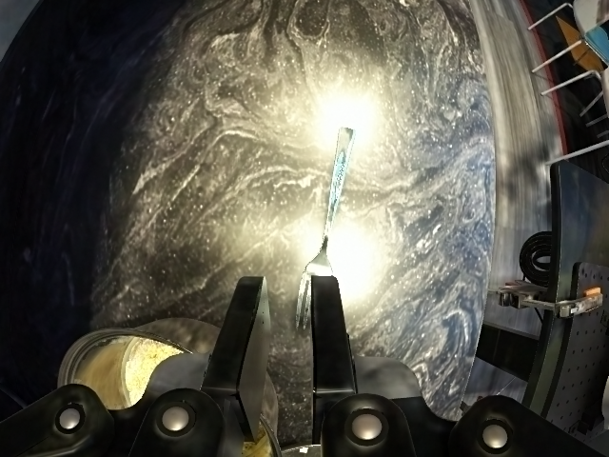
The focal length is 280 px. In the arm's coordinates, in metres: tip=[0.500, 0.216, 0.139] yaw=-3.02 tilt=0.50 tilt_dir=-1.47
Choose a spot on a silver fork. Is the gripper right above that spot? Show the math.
Silver fork: at (341, 164)
Going straight down, the gripper lands at: (297, 272)
Offset right in the picture ≈ 0.040 m
Offset up in the picture ≈ 0.095 m
Picture right, in the arm's axes = (cos(yaw), sin(yaw)) = (cos(-3.02), sin(-3.02)) = (-0.993, -0.121)
Picture up, in the arm's axes = (-sin(yaw), cos(yaw)) = (0.121, -0.993)
Move = offset right × picture right + offset up × picture up = 0.040 × (-0.993, -0.121) + 0.095 × (0.121, -0.993) = (-0.028, -0.099) m
New position = tip + move = (0.500, 0.216) + (-0.028, -0.099) = (0.472, 0.117) m
Length of the move = √((-0.028)² + (-0.099)²) = 0.103 m
Lined up (within 0.02 m)? 0.103 ≥ 0.02, so no
